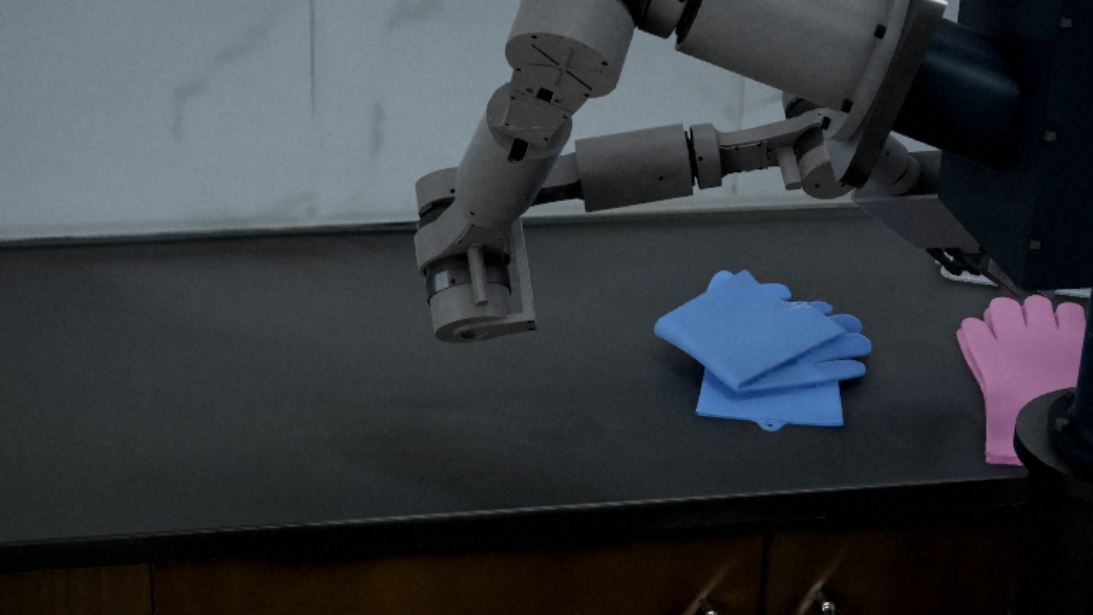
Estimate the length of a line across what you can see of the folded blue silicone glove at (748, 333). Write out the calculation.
Physical size ≈ 17.5 cm
Endpoints: (680, 306), (853, 377)
Apparent size = √((853 − 680)² + (377 − 306)²) = 187 px
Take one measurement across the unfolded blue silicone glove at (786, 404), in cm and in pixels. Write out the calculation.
Physical size ≈ 12.8 cm
Endpoints: (698, 396), (842, 410)
Apparent size = √((842 − 698)² + (410 − 396)²) = 145 px
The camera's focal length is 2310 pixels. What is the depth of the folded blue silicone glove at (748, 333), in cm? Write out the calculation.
Distance from the camera = focal length × physical size ÷ apparent size = 2310 × 17.5 ÷ 187 = 216.2 cm
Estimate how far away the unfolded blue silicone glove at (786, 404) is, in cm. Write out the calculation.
Distance from the camera = focal length × physical size ÷ apparent size = 2310 × 12.8 ÷ 145 = 203.9 cm
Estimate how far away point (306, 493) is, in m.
1.897
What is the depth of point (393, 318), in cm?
220.5
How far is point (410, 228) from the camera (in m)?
2.402
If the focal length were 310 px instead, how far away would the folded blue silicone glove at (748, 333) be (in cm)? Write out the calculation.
Distance from the camera = focal length × physical size ÷ apparent size = 310 × 17.5 ÷ 187 = 29.0 cm
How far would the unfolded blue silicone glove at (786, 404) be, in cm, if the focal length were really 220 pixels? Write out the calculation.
Distance from the camera = focal length × physical size ÷ apparent size = 220 × 12.8 ÷ 145 = 19.4 cm
